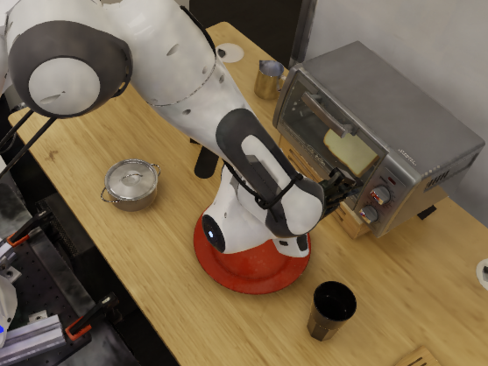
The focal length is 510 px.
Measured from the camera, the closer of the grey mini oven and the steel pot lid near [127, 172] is the grey mini oven.
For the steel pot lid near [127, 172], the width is twelve centimetres.
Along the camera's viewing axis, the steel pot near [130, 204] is one hundred fifteen centimetres out.
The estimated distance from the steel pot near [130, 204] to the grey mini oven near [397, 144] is fifty-eight centimetres.
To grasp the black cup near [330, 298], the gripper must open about eight centimetres.
